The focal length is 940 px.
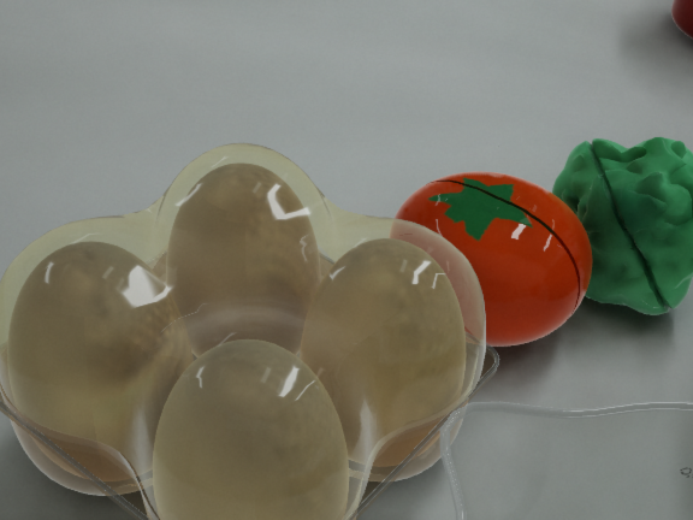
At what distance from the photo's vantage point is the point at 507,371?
0.278 metres

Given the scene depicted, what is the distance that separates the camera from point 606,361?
284 mm

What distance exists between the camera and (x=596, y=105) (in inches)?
16.24

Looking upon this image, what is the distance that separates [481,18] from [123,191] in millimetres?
227

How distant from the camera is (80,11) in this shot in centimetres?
45.7

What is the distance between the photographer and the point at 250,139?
1.226 ft

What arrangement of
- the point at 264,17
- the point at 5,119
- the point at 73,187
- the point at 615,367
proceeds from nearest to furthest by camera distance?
the point at 615,367 < the point at 73,187 < the point at 5,119 < the point at 264,17

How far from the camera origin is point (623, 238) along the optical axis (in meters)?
0.284

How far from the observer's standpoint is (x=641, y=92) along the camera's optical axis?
425 mm

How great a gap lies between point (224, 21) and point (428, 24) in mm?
101

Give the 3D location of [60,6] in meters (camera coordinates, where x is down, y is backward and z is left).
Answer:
(-0.123, -0.460, 0.138)

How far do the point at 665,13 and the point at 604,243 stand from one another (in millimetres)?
263

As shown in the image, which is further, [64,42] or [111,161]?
[64,42]

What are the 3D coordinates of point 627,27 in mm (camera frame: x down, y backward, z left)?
(-121, -481, -146)

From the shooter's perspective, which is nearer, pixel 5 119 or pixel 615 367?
pixel 615 367

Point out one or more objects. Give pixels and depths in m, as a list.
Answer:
- green toy vegetable [631,219]: 0.279 m

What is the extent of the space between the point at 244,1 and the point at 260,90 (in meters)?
0.094

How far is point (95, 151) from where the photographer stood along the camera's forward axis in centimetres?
36.1
